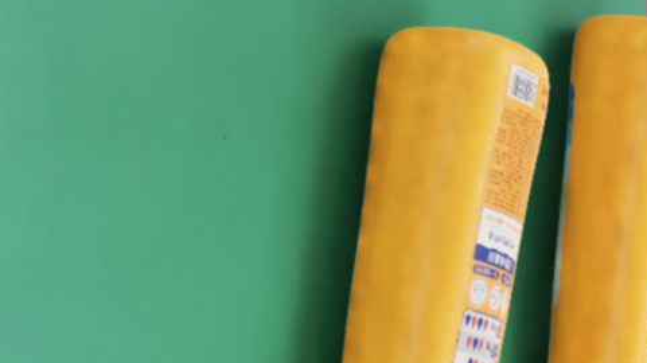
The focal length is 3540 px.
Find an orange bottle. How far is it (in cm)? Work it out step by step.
Position in the image: (455, 90)
Opposite edges: (348, 306), (505, 327)
Apparent size = sqrt((505 - 348)^2 + (327 - 306)^2) = 158 px
True size: about 7.8 cm
Distance = focal length * true size / apparent size = 3540 * 7.8 / 158 = 174.8 cm
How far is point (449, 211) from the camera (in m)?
1.626
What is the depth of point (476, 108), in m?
1.633
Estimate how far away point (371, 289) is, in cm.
163.0
